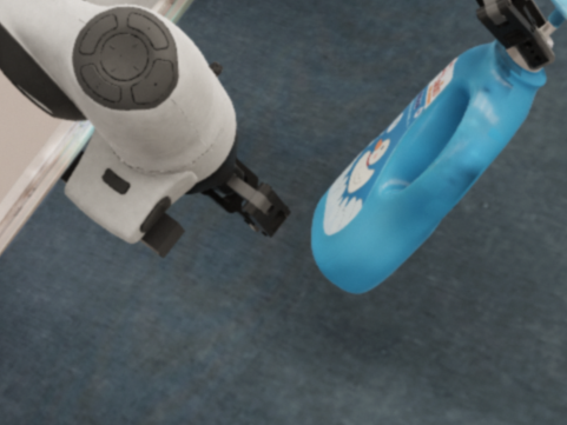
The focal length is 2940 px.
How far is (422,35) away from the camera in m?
2.70

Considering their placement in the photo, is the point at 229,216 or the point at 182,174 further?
the point at 229,216

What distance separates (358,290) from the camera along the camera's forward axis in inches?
94.32

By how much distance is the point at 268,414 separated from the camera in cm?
245.2

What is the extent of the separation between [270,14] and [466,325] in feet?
1.28

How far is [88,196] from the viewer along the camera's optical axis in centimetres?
206.1

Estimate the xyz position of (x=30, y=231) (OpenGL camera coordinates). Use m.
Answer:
(-0.222, -0.016, -2.571)

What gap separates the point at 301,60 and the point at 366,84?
0.214ft

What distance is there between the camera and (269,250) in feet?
8.38

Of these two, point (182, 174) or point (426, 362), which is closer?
point (182, 174)

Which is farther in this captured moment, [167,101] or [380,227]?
[380,227]

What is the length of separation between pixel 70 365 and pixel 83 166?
17.85 inches

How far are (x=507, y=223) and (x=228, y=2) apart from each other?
35.7 centimetres

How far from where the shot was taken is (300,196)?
8.497 feet

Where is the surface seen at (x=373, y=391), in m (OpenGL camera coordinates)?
(0.075, -0.150, -2.465)

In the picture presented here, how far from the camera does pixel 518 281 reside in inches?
99.62

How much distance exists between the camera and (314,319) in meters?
2.51
